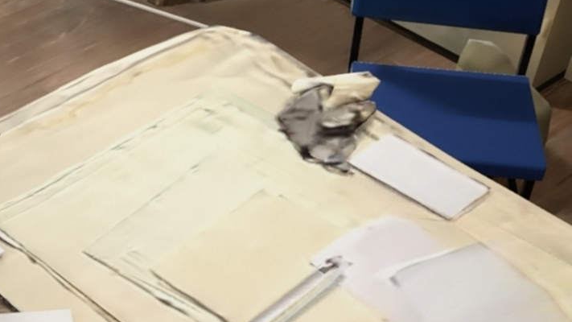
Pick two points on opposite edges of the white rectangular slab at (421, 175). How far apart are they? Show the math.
Actual size ~ 20.3 cm
Edge pixels: (361, 142), (469, 203)
Apparent size = sqrt((469 - 361)**2 + (203 - 142)**2) = 124 px
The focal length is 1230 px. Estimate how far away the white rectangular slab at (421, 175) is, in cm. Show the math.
Depth = focal length * actual size / apparent size = 1230 * 20.3 / 124 = 201.4 cm
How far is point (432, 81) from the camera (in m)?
2.604
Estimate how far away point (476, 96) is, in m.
2.572
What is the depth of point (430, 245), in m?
1.792
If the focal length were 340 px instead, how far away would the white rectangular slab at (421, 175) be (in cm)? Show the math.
Depth = focal length * actual size / apparent size = 340 * 20.3 / 124 = 55.7 cm
